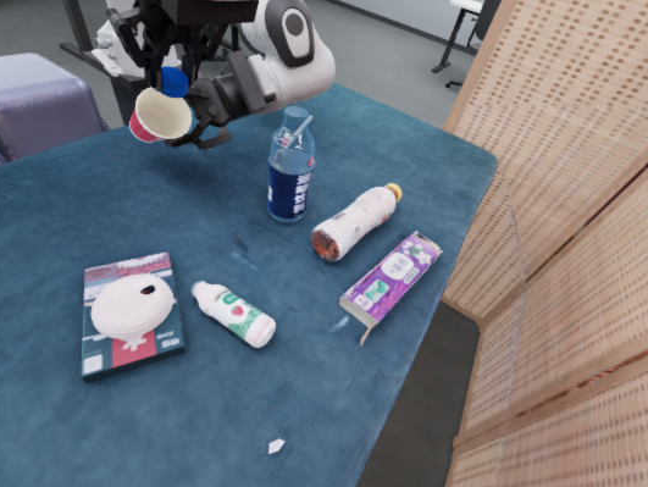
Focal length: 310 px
the red paper cup at x=172, y=116 distance from viewpoint (centimeters):
56
farther from lens, the flat box at x=151, y=346 or the blue bottle at x=284, y=154:
blue bottle
distance from camera to the purple box at x=417, y=254 (centimeters):
51
Euclidean the white bottle at x=364, y=211–the blue bottle at x=284, y=154 (centimeters):
16
camera depth of the point at x=370, y=293 (centimeters):
45
shallower of the point at x=302, y=429 and the white bottle at x=364, y=211:
point at x=302, y=429
depth reading for the point at x=621, y=64 (centimeters):
64
the point at x=586, y=294 depth (centimeters):
73
